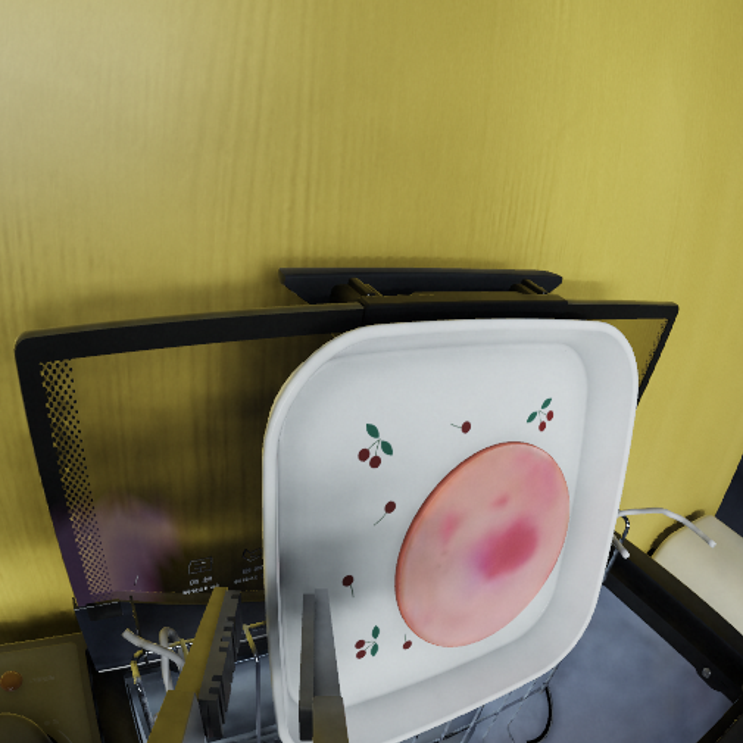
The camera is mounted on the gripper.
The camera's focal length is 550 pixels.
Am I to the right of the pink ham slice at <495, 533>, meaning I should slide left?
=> no
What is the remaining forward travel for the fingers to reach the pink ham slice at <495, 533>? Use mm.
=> 44 millimeters
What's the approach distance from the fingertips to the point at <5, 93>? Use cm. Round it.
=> 2 centimeters
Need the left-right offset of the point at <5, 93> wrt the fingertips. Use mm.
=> left: 78 millimeters
